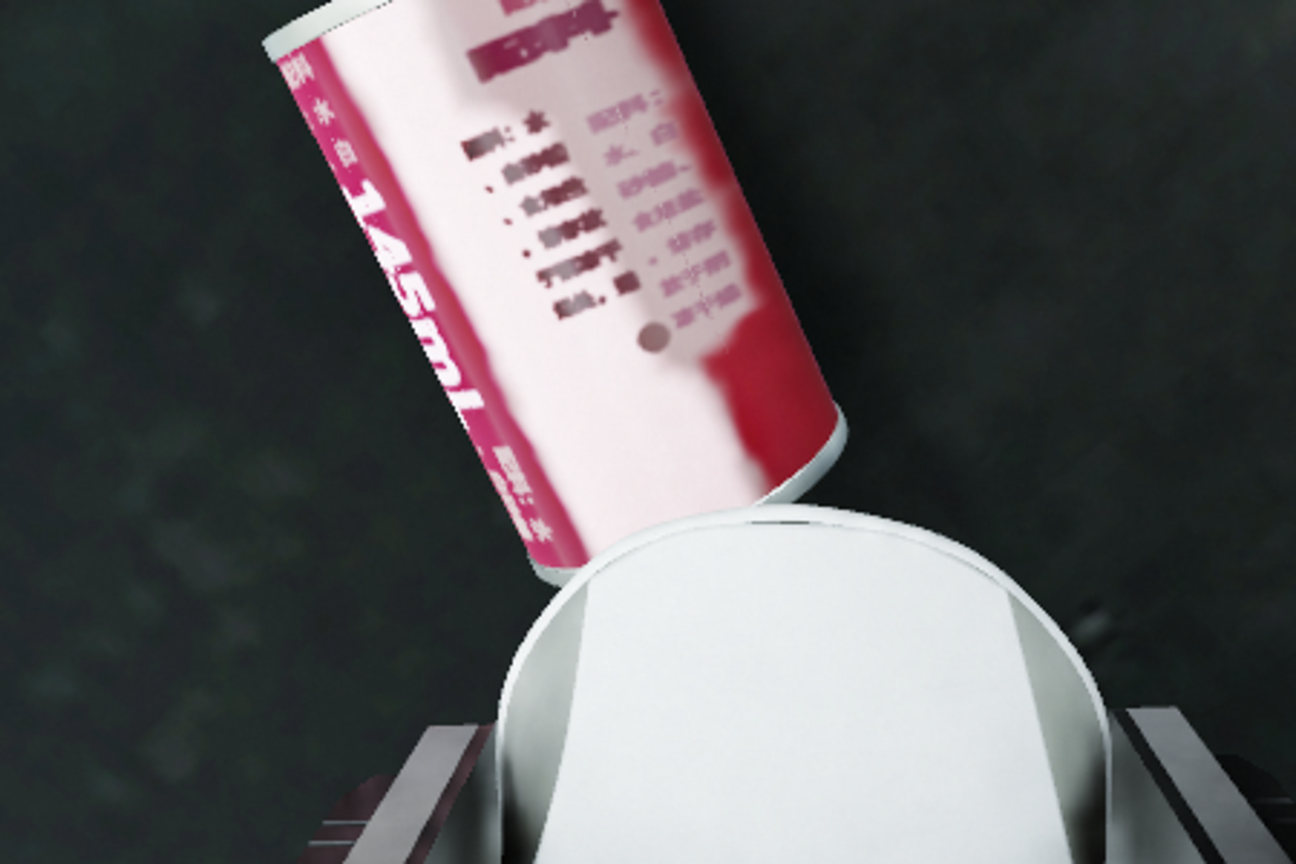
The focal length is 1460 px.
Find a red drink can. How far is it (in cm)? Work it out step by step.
Location: (548, 257)
Edges: (408, 316), (733, 175)
Span in pixels = sqrt((733 - 408)^2 + (316 - 175)^2) = 354 px
Physical span ≈ 5.0 cm
Depth = focal length * physical span / span in pixels = 1460 * 5.0 / 354 = 20.6 cm
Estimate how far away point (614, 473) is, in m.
0.201
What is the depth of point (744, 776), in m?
0.124
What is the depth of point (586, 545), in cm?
20.7
